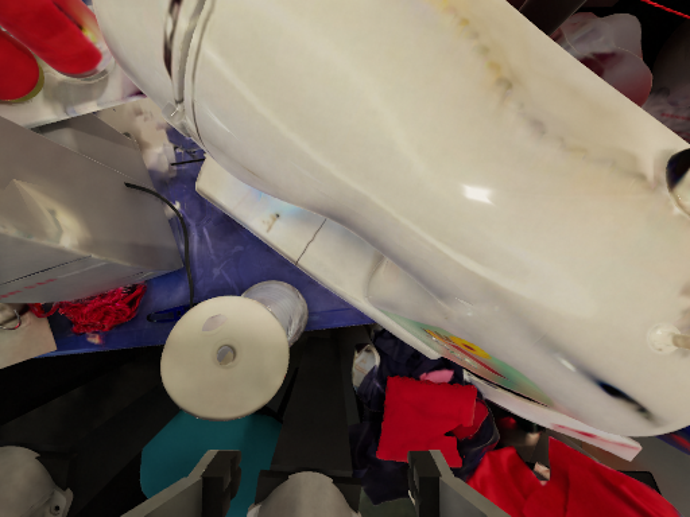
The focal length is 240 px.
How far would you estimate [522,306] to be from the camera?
0.122 m

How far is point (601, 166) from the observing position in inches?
4.42

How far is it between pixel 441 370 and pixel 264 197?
2.083 ft

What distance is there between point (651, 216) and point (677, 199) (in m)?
0.014

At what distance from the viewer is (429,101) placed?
111mm

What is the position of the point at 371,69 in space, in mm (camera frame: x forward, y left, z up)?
(111, -12, 87)

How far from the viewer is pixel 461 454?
26.24 inches

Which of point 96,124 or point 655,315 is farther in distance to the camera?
point 96,124

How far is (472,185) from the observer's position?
0.110 metres

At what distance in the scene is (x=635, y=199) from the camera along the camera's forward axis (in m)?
0.113

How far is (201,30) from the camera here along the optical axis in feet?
0.354

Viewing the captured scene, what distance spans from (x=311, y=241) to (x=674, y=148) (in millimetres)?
288

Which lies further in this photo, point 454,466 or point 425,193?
point 454,466

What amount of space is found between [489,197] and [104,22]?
20.2cm

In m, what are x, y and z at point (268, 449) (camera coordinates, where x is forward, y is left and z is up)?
(0.699, 0.219, -0.549)

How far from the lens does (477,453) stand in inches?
27.19

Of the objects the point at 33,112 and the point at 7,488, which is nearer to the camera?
the point at 33,112

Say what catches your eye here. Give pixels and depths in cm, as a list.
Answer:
- white spool [247, 348]: 23.5 cm
- red fabric [418, 430]: 62.2 cm
